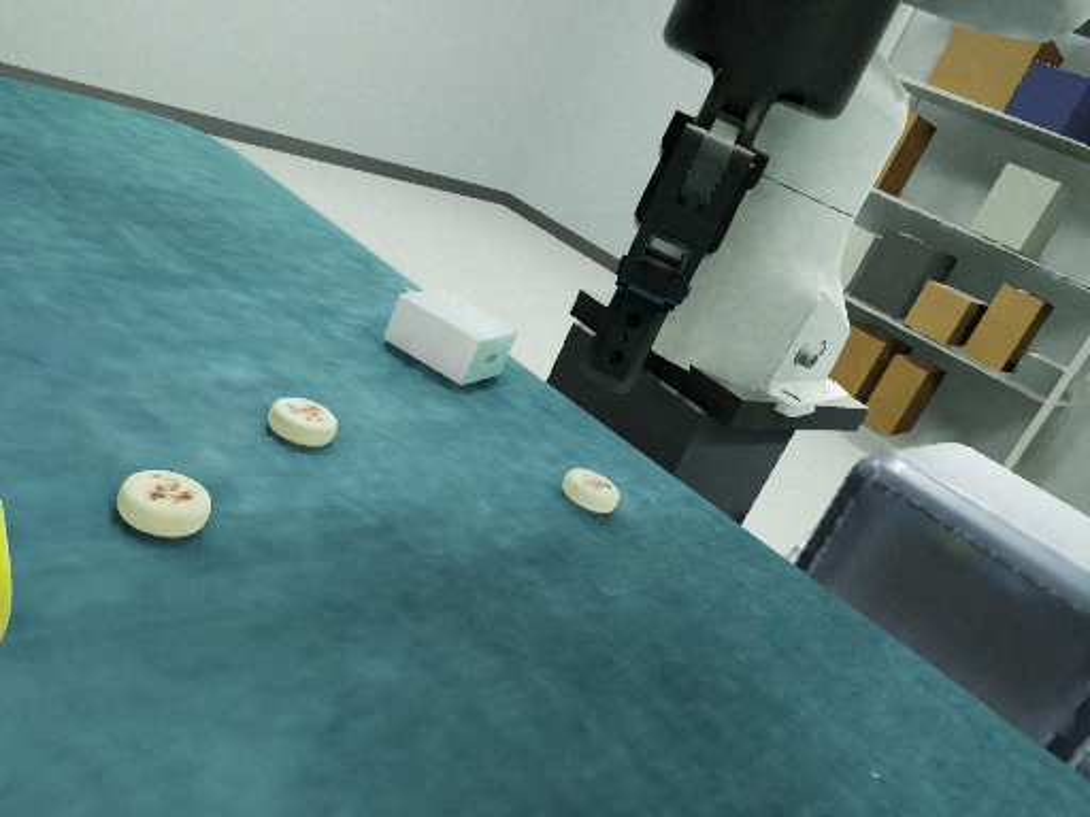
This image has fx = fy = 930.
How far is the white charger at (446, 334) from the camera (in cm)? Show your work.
True size ≈ 6.8 cm
Endpoints: (396, 305), (502, 366)
Apparent size = √((502 − 396)² + (366 − 305)²) = 122 px
Depth = focal length × true size / apparent size = 930 × 6.8 / 122 = 51.8 cm
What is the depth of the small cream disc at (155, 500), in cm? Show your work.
True size ≈ 2.6 cm
Endpoints: (120, 489), (208, 518)
Apparent size = √((208 − 120)² + (518 − 489)²) = 93 px
Depth = focal length × true size / apparent size = 930 × 2.6 / 93 = 26.0 cm
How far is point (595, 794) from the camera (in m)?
0.254
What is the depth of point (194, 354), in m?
0.395
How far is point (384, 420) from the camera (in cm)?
41.4
